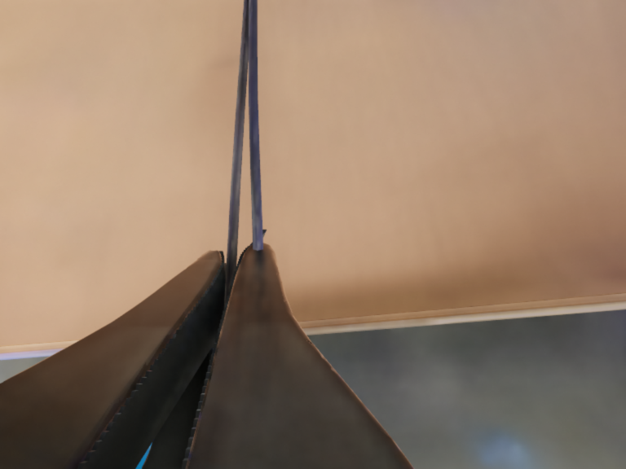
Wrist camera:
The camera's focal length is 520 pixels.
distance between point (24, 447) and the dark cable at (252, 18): 9.2 cm
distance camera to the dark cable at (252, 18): 10.8 cm
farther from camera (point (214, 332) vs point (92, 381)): point (214, 332)
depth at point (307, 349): 5.4 cm
